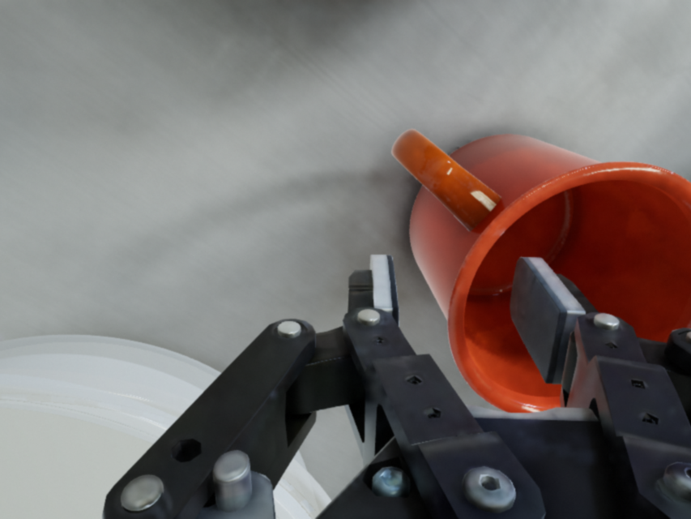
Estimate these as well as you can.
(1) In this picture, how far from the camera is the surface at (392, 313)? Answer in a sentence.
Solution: The distance from the camera to the surface at (392, 313) is 13.0 centimetres.
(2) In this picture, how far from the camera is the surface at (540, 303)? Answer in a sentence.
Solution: The distance from the camera to the surface at (540, 303) is 14.2 centimetres.
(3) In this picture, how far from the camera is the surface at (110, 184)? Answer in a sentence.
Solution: The distance from the camera to the surface at (110, 184) is 20.9 centimetres.
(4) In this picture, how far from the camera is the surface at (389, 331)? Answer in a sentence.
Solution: The distance from the camera to the surface at (389, 331) is 11.6 centimetres.
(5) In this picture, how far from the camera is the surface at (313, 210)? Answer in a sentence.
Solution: The distance from the camera to the surface at (313, 210) is 22.4 centimetres.
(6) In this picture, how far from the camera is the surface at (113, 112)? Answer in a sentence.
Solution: The distance from the camera to the surface at (113, 112) is 19.8 centimetres.
